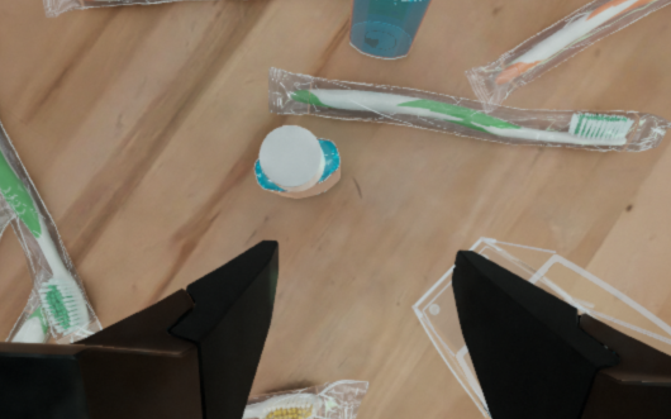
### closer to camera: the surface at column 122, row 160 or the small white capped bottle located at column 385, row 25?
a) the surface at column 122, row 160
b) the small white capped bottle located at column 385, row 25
b

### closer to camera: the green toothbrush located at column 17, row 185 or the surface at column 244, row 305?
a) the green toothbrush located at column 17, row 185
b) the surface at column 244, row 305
b

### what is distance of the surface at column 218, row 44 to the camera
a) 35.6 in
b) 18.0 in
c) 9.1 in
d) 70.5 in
c

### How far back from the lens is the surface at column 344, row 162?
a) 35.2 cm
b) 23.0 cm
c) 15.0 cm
b

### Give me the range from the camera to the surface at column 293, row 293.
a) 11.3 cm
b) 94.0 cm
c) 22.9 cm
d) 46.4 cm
c

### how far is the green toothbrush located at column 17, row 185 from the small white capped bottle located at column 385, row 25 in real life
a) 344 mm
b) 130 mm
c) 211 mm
c

